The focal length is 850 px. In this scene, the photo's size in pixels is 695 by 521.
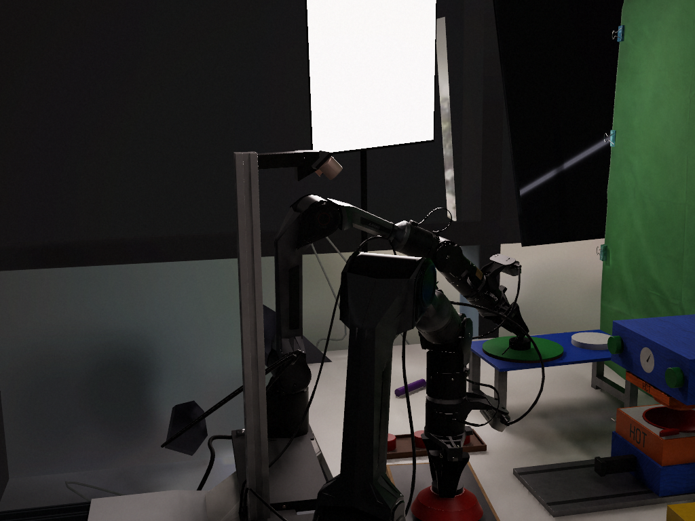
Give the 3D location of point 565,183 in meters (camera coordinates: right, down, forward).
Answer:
(0.547, -0.193, 2.125)

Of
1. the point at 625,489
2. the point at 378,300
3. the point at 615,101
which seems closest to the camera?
the point at 378,300

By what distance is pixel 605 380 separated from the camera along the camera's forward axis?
1.755 metres

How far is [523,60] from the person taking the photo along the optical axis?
6.886 ft

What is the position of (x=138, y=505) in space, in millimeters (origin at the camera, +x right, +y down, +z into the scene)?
(-328, 385, 1334)

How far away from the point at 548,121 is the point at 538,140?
0.060 metres

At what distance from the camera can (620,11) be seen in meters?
2.230

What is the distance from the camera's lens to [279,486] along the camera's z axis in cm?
134.4

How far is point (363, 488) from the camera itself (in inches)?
36.78

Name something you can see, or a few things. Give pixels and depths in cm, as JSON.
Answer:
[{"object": "machine", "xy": [655, 369], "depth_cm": 130.5}]

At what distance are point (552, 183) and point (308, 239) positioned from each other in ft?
2.923

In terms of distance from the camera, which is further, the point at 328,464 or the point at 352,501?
the point at 328,464

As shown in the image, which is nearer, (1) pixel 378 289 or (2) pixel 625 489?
(1) pixel 378 289

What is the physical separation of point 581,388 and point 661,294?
0.851ft

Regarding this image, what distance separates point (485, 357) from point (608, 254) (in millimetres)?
470

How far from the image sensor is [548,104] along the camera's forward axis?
2119mm

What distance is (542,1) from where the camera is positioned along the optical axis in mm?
2133

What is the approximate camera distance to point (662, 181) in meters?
1.682
